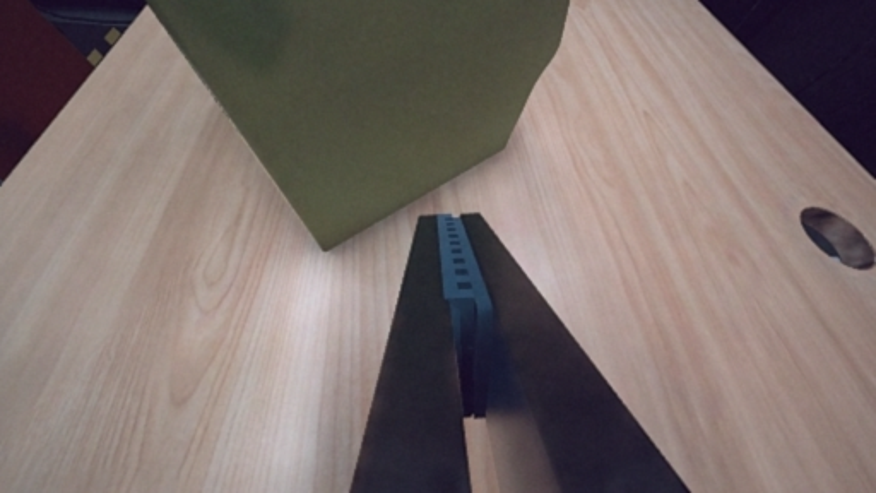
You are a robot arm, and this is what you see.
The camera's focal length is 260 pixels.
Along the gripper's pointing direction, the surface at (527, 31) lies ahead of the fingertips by 0.069 meters.
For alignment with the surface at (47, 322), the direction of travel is left.
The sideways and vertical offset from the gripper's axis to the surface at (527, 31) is 0.037 meters right and 0.072 meters up.
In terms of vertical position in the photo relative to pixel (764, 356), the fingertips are further up.
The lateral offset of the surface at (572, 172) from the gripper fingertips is 0.095 meters right.
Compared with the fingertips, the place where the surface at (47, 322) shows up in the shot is lower.
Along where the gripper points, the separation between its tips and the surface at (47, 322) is 0.027 meters.
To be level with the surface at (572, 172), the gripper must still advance 0.119 meters.
